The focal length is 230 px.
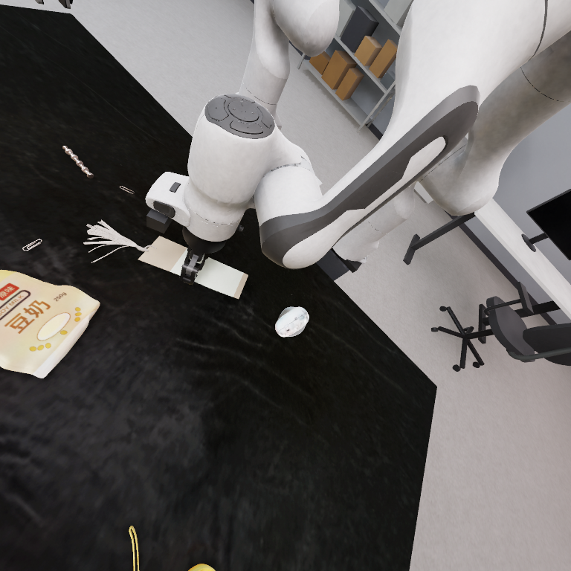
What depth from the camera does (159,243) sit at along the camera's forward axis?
0.486m

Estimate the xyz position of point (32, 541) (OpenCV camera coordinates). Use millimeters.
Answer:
(-303, 307, 273)

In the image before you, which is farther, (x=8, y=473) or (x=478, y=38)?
(x=8, y=473)

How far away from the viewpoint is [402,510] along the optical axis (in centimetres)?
50.4

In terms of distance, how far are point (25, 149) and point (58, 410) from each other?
19.53 inches

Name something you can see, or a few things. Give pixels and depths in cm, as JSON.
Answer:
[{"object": "white computer mouse", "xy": [291, 317], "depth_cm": 53.8}, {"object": "bookmark", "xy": [163, 259], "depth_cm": 47.7}]

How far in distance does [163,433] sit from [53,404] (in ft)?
0.513

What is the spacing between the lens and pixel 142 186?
527 mm

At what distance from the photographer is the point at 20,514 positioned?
0.907 feet

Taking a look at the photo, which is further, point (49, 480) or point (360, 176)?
point (49, 480)

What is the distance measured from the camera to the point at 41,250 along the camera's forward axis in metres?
0.391

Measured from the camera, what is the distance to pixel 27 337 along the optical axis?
1.057ft

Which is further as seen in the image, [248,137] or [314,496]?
[314,496]

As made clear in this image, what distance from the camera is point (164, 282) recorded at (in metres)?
0.465

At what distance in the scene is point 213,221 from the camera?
12.39 inches

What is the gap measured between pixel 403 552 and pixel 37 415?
0.710m

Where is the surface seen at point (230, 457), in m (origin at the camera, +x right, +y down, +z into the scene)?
(-0.095, 0.301, 0.397)

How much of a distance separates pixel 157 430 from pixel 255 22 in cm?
87.6
